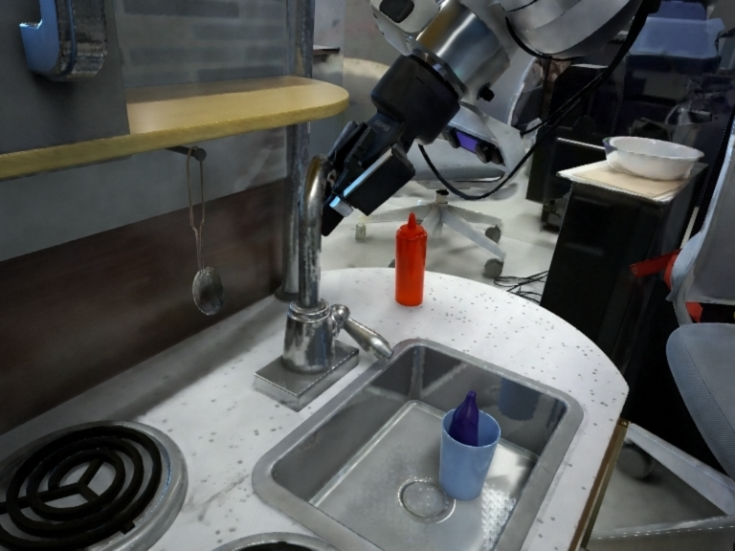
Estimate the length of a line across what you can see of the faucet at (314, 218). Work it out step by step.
True size ≈ 12.8 cm
Edge pixels: (301, 305), (324, 154)
Apparent size = sqrt((324 - 301)^2 + (305 - 154)^2) = 153 px
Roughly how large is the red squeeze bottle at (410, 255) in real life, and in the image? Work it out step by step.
True size ≈ 11.0 cm
Edge pixels: (409, 306), (411, 213)
Apparent size = sqrt((411 - 409)^2 + (306 - 213)^2) = 93 px
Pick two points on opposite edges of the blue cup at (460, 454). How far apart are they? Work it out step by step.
True size ≈ 4.3 cm
Edge pixels: (440, 453), (492, 457)
Apparent size = sqrt((492 - 440)^2 + (457 - 453)^2) = 52 px
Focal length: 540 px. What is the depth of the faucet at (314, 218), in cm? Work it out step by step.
Distance = focal length * true size / apparent size = 540 * 12.8 / 153 = 45.2 cm
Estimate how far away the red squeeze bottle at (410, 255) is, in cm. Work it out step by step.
Distance = focal length * true size / apparent size = 540 * 11.0 / 93 = 63.9 cm
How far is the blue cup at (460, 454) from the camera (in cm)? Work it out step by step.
Distance = focal length * true size / apparent size = 540 * 4.3 / 52 = 44.7 cm
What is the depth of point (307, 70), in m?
0.513
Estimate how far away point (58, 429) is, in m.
0.402
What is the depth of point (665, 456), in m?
1.052
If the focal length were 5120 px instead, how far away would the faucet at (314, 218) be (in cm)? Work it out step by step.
Distance = focal length * true size / apparent size = 5120 * 12.8 / 153 = 428.3 cm
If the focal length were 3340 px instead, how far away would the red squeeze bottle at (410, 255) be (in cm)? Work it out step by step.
Distance = focal length * true size / apparent size = 3340 * 11.0 / 93 = 395.1 cm
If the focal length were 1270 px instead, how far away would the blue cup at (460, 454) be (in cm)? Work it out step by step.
Distance = focal length * true size / apparent size = 1270 * 4.3 / 52 = 105.0 cm
